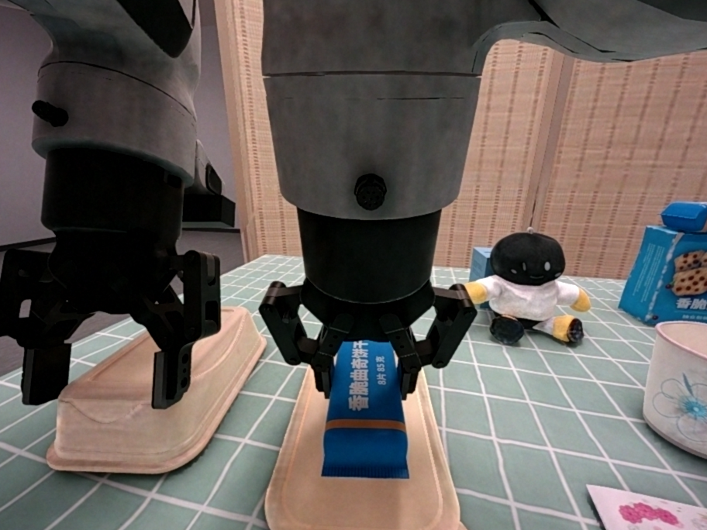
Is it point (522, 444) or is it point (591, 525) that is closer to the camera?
point (591, 525)

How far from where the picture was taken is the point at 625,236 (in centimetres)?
87.0

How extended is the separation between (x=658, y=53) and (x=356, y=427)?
19.9cm

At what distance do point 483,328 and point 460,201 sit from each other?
67.5 cm

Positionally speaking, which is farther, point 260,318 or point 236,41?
point 236,41

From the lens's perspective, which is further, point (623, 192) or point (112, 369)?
point (623, 192)

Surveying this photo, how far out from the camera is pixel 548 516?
16.9cm

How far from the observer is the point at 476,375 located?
29.1 cm

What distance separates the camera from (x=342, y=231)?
4.62 inches

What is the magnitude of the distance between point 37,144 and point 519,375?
428 millimetres

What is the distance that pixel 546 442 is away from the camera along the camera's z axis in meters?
0.217

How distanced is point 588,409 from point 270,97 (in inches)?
13.56

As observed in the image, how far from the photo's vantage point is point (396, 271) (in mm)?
128

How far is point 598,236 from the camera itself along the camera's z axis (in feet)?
2.913

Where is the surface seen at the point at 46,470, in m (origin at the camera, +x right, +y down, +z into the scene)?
(-0.217, 0.146, 0.202)

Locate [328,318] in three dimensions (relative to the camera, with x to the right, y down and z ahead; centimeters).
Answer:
(-1.6, 3.5, 17.8)

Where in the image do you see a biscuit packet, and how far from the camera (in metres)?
(368, 383), 0.206 metres

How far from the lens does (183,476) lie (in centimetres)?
19.6
